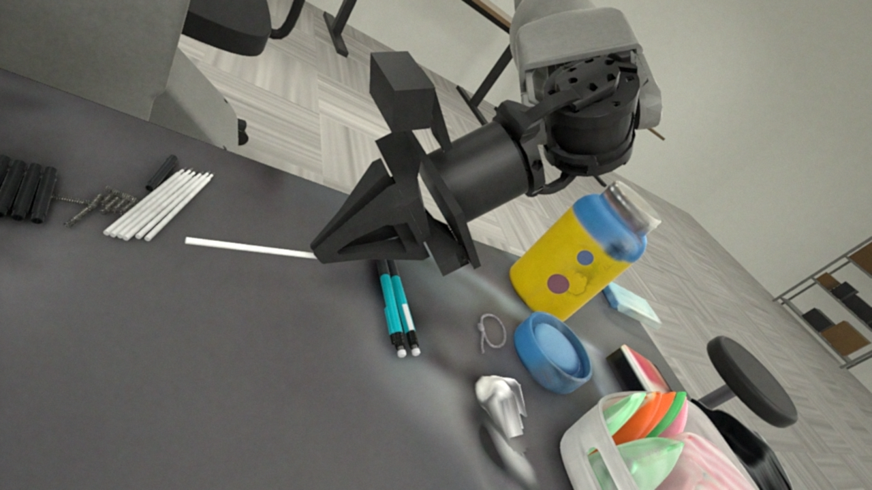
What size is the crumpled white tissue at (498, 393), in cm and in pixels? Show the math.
Physical span ≈ 5.1 cm
Edges: (485, 376), (521, 421)
Span in the image = sqrt((521 - 485)^2 + (421 - 376)^2) = 58 px
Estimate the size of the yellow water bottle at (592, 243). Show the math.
Physical span ≈ 19.9 cm
Edges: (529, 308), (640, 196)
Span in the image = sqrt((640 - 529)^2 + (308 - 196)^2) = 158 px
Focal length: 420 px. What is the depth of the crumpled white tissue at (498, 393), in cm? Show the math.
Distance from the camera = focal length * physical span / span in the image = 420 * 5.1 / 58 = 36.9 cm
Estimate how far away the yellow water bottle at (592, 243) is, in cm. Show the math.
Distance from the camera = focal length * physical span / span in the image = 420 * 19.9 / 158 = 52.9 cm
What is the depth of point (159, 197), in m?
0.337
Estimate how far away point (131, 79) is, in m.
0.524
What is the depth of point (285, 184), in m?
0.448
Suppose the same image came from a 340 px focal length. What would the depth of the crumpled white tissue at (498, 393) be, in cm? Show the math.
Distance from the camera = focal length * physical span / span in the image = 340 * 5.1 / 58 = 29.9 cm
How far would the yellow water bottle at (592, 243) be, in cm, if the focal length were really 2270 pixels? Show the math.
Distance from the camera = focal length * physical span / span in the image = 2270 * 19.9 / 158 = 285.9 cm
